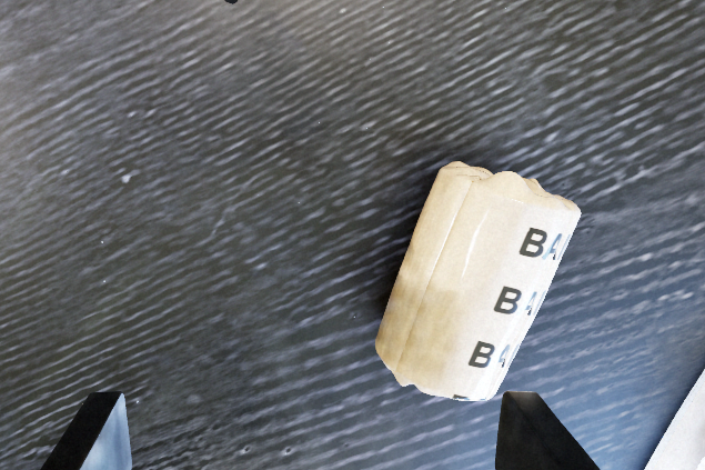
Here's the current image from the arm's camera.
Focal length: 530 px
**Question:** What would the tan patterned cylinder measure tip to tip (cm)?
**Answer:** 8.0

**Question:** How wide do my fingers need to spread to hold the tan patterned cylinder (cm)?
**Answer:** 4.9

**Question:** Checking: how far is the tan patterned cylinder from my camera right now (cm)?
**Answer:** 18.3

